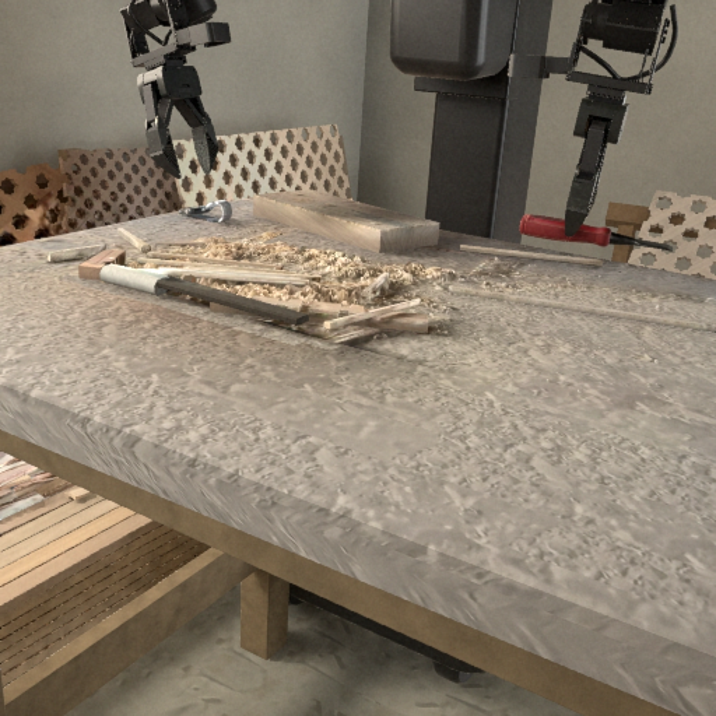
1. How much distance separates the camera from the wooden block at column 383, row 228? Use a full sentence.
The wooden block at column 383, row 228 has a depth from the camera of 1189 mm.
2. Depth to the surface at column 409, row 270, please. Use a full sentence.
The surface at column 409, row 270 sits 1094 mm from the camera.
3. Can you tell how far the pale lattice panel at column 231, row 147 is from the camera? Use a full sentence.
The depth of the pale lattice panel at column 231, row 147 is 2585 mm.
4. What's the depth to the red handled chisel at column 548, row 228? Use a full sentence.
The red handled chisel at column 548, row 228 is at a depth of 1103 mm.
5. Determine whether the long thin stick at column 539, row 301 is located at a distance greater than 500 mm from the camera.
Yes.
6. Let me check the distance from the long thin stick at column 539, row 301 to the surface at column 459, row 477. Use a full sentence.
Between the long thin stick at column 539, row 301 and the surface at column 459, row 477, the distance is 450 mm.
